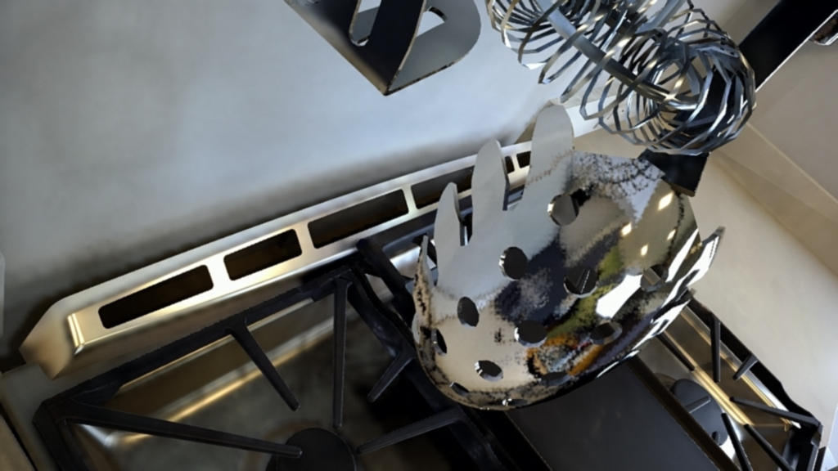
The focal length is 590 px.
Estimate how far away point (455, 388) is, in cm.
14.2
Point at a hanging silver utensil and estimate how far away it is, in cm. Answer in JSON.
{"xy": [671, 55], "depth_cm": 9.3}
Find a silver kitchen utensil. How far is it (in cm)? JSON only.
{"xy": [621, 244], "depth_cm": 10.8}
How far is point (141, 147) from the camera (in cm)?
40.2
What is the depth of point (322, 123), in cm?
53.2
